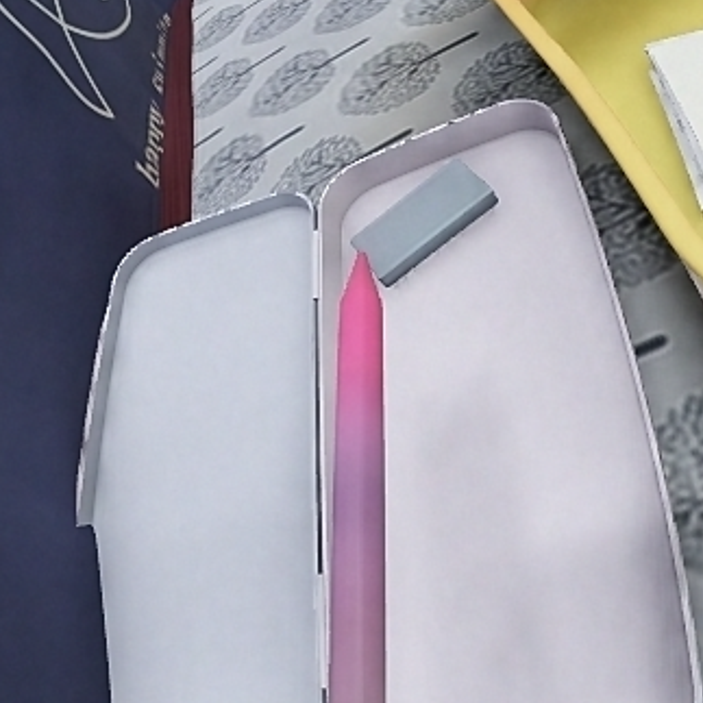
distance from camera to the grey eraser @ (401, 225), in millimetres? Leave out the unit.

228

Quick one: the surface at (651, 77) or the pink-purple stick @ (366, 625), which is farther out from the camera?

surface at (651, 77)

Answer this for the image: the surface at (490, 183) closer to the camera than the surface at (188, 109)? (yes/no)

Yes.

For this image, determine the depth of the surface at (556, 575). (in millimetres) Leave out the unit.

154

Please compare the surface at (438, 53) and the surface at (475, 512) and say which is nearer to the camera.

surface at (475, 512)

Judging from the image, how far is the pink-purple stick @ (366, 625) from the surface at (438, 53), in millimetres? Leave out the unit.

264

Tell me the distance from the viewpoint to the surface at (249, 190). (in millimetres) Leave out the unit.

305

